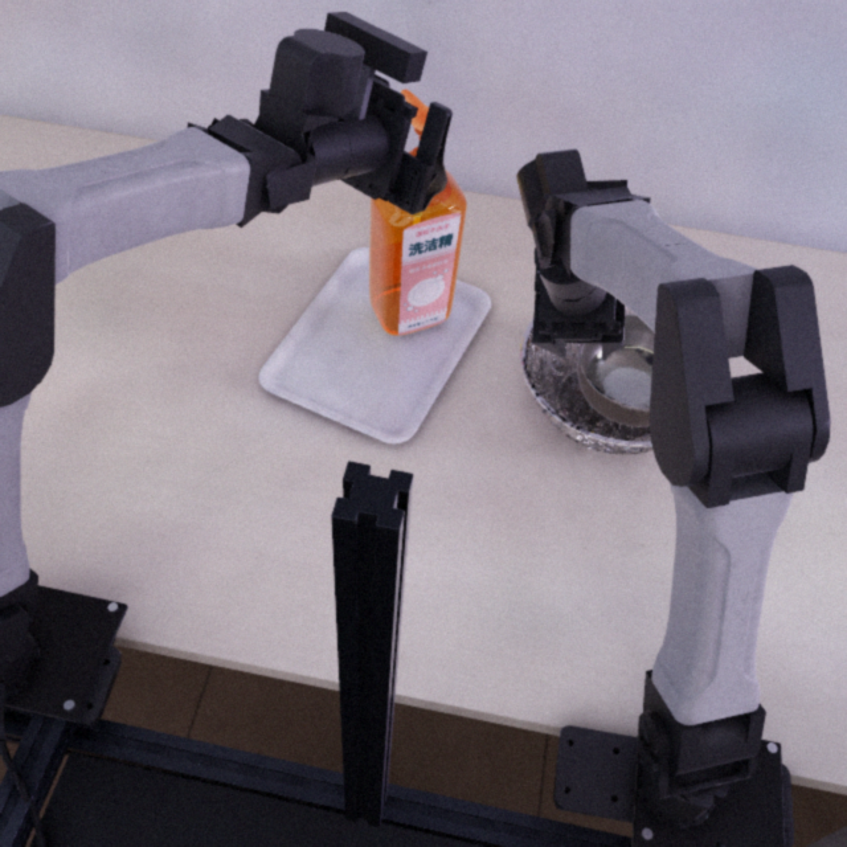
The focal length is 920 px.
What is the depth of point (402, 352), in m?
1.076
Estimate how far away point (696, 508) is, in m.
0.580
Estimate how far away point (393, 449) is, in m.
1.001
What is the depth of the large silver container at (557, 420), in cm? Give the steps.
Real size ≈ 15.9 cm
Edges: (520, 350), (629, 455)
Size in the image = √((629 - 520)² + (455 - 350)²) = 151 px
Distance = focal length × real size / size in the image = 920 × 15.9 / 151 = 96.9 cm
